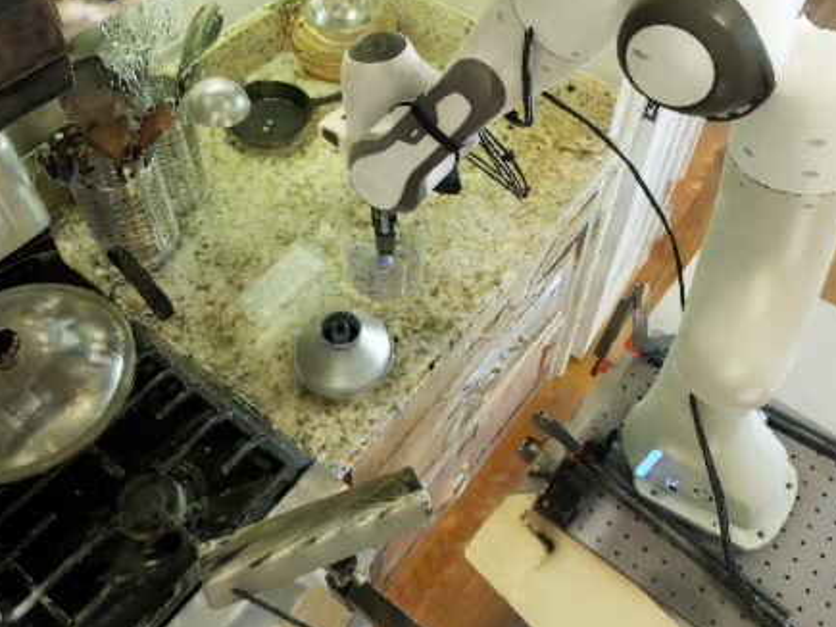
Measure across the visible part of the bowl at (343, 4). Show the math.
Actual span ≈ 13.6 cm
Opposite edges: (305, 14), (381, 14)
Span in the image = 381 - 305 = 76 px
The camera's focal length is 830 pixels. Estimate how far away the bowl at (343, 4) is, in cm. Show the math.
Distance = focal length * actual span / span in the image = 830 * 13.6 / 76 = 148.5 cm
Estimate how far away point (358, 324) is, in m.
1.095
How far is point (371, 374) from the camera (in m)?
1.084
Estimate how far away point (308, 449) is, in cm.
105.9
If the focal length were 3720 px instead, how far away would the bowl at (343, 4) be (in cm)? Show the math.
Distance = focal length * actual span / span in the image = 3720 * 13.6 / 76 = 665.7 cm
